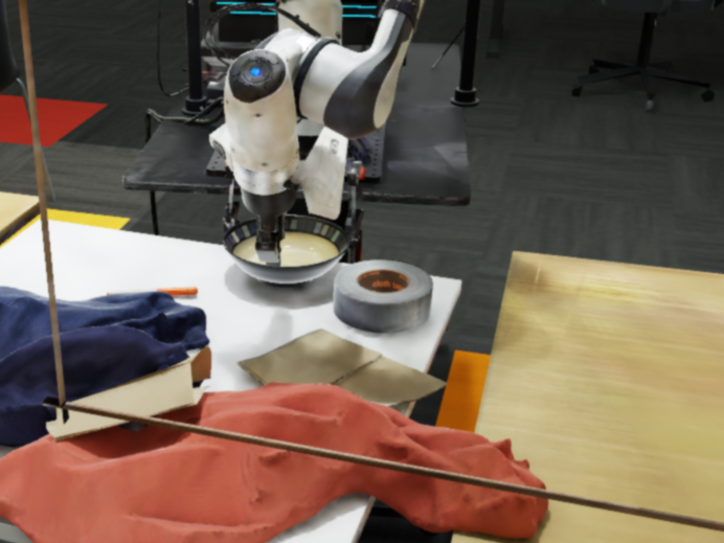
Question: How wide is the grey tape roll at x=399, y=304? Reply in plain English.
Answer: roughly 0.14 meters

